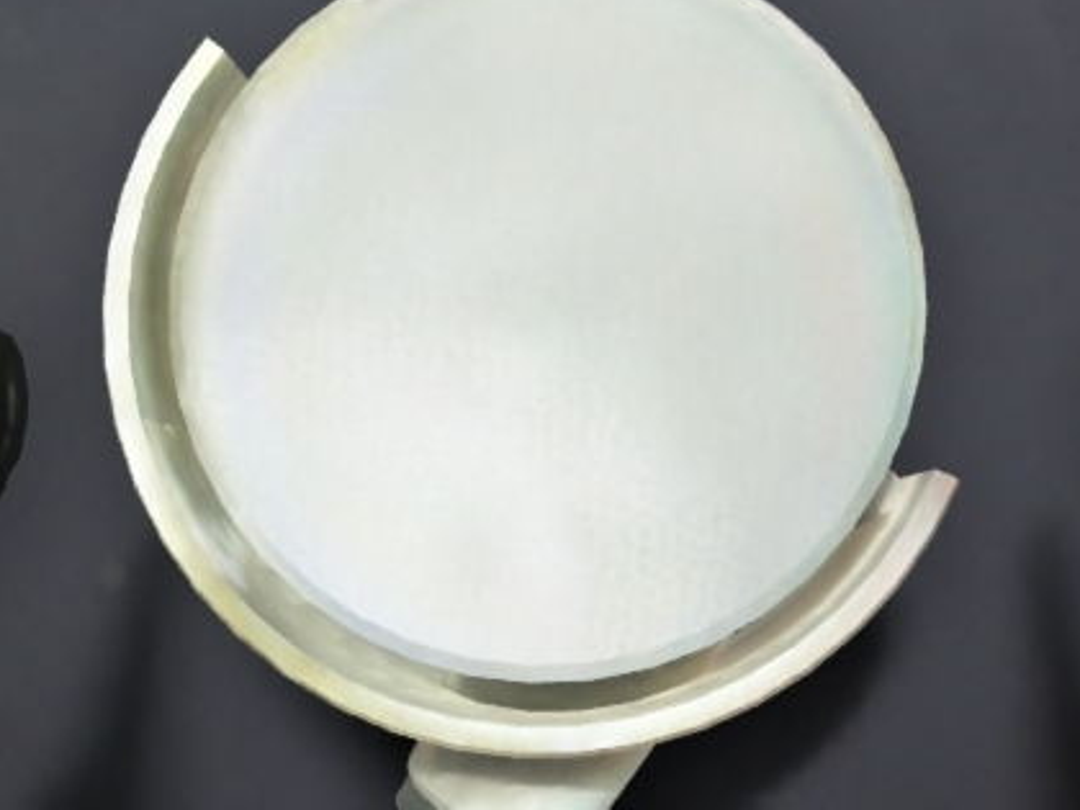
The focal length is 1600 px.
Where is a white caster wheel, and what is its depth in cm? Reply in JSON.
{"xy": [641, 430], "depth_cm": 8.7}
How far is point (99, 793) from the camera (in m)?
0.119
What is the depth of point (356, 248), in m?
0.088
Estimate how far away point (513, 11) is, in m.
0.091
